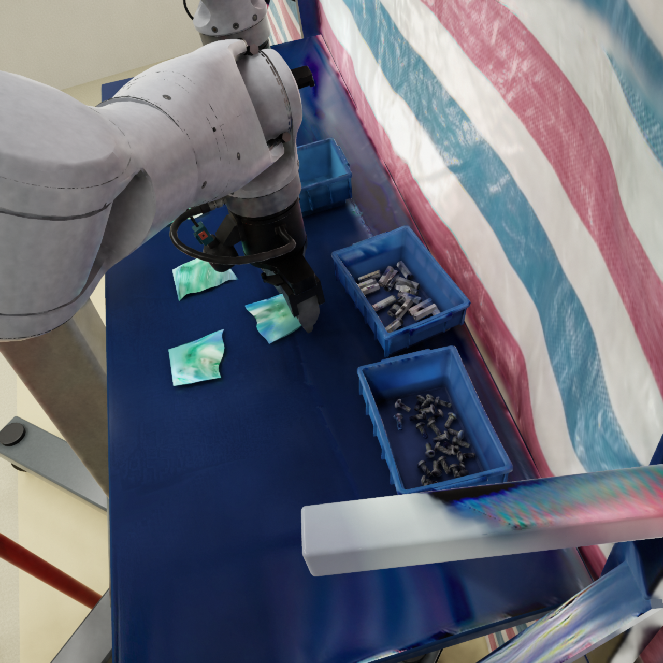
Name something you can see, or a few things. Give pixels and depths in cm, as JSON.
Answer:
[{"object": "green bag", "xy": [189, 365], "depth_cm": 77.7}]

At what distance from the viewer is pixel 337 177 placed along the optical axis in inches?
35.62

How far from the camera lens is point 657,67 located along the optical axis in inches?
14.51

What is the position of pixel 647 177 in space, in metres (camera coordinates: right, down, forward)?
(0.174, -0.085, 0.394)

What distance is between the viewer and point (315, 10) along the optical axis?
1293 millimetres

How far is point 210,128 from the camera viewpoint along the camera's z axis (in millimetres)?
482

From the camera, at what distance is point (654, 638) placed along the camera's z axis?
50.8 cm

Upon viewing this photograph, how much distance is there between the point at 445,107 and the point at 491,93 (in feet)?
0.382

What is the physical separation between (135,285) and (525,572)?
570 millimetres

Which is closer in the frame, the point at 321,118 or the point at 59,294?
the point at 59,294

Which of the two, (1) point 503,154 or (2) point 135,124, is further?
(1) point 503,154

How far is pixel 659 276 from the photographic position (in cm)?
39.4

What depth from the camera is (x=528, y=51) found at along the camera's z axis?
60.2 cm

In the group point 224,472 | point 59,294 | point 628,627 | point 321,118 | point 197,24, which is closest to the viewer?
point 59,294

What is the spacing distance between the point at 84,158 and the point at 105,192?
0.020 meters

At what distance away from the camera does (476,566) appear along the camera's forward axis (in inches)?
23.24

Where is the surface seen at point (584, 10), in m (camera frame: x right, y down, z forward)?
(0.173, -0.219, 0.487)

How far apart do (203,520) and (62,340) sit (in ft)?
1.166
